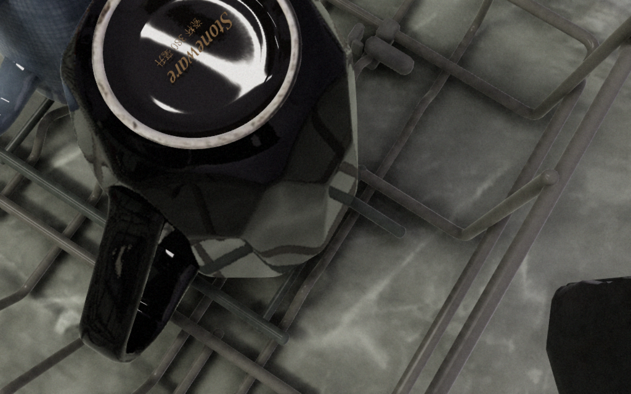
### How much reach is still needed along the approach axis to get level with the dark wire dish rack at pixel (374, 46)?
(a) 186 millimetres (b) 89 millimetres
(a) 186 millimetres

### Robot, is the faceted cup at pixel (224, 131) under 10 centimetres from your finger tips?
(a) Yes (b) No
(a) Yes

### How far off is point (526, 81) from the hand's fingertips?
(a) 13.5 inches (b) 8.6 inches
(b) 8.6 inches

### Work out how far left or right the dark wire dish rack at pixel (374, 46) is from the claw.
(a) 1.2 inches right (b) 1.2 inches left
(a) 1.2 inches right

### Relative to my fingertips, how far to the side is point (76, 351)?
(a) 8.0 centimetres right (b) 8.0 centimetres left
(b) 8.0 centimetres left

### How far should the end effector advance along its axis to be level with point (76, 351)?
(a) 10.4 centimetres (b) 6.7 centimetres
(a) 10.4 centimetres

